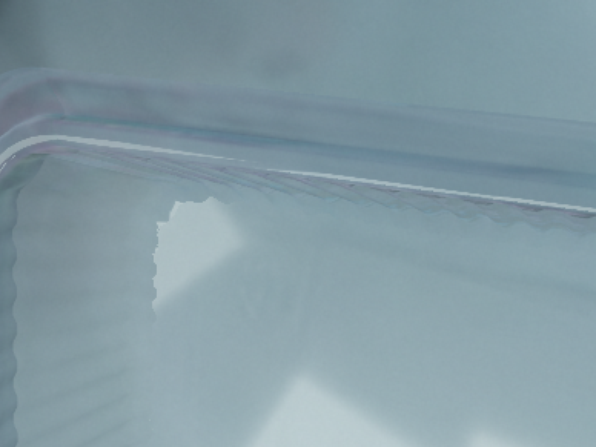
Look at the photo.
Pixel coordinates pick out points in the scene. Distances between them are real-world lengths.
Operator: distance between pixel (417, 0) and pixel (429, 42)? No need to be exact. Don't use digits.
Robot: One centimetre
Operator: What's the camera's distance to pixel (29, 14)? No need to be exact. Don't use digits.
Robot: Twenty-three centimetres
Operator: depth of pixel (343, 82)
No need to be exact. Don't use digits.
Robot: Twenty centimetres
